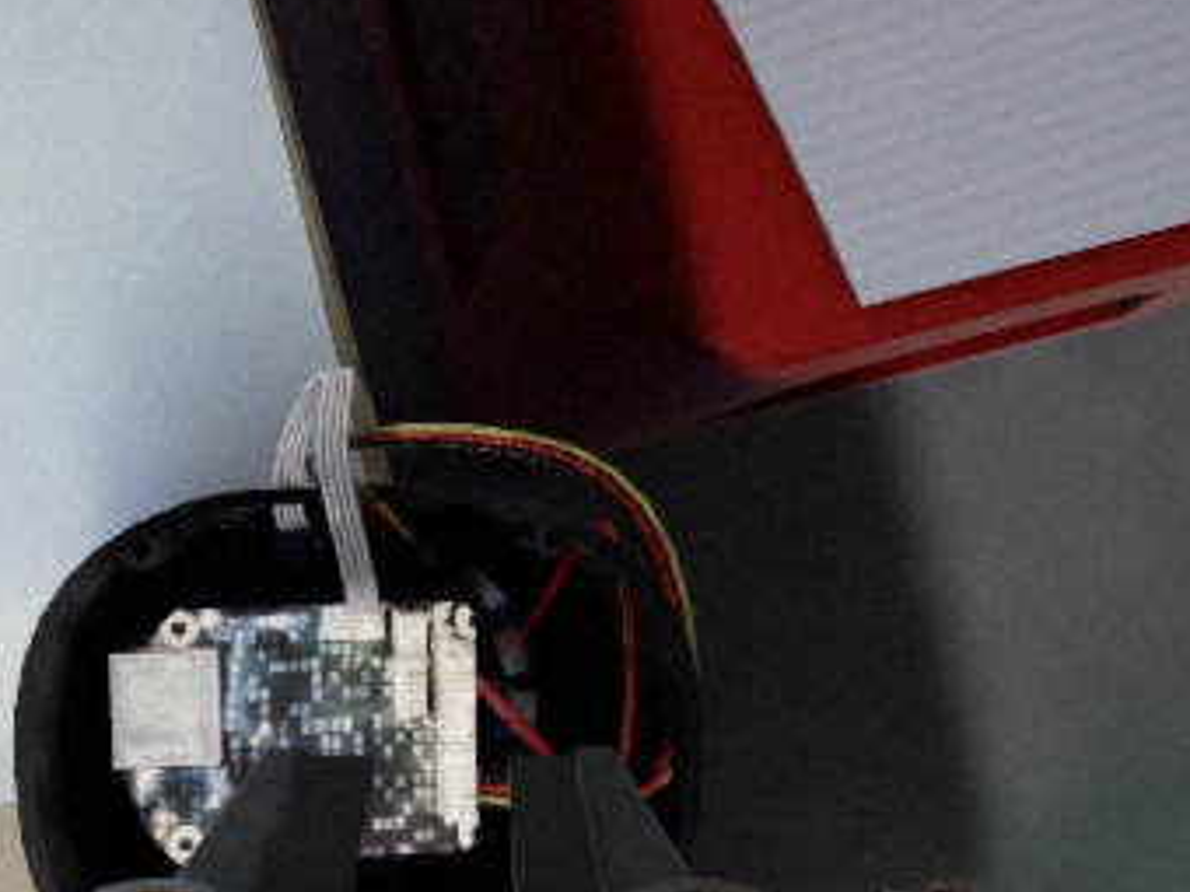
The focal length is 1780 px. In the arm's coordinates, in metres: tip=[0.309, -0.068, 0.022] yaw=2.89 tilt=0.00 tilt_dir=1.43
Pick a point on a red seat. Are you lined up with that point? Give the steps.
Red seat: pixel (628, 302)
Where the gripper would land: (445, 747)
Offset right in the image ≈ 0.052 m
Offset up in the image ≈ 0.050 m
Image right, in the arm's axes = (cos(yaw), sin(yaw)) = (cos(2.89), sin(2.89)) = (-0.969, 0.249)
Image up, in the arm's axes = (-sin(yaw), cos(yaw)) = (-0.249, -0.969)
Move = offset right × image right + offset up × image up = 0.052 × (-0.969, 0.249) + 0.050 × (-0.249, -0.969) = (-0.063, -0.036) m
New position = tip + move = (0.309, -0.068) + (-0.063, -0.036) = (0.246, -0.104) m
Distance to move = √((-0.063)² + (-0.036)²) = 0.073 m
Lined up (within 0.02 m)? 0.073 ≥ 0.02, so no
